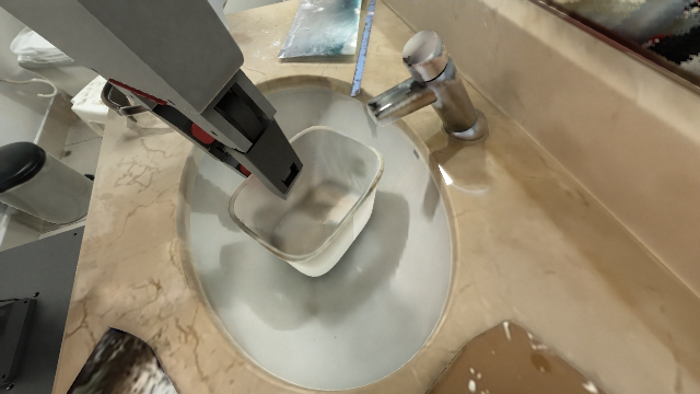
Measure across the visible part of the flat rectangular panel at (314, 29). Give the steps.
Actual span ≈ 12.7 cm
Edges: (290, 29), (358, 29)
Apparent span = 358 - 290 = 68 px
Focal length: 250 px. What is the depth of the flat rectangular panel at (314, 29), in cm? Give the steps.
Depth = focal length · actual span / apparent span = 250 · 12.7 / 68 = 46.7 cm
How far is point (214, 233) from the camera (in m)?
0.329
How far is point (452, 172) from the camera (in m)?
0.285
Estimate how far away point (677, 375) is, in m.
0.182
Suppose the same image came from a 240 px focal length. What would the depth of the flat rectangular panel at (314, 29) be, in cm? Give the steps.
Depth = focal length · actual span / apparent span = 240 · 12.7 / 68 = 44.8 cm
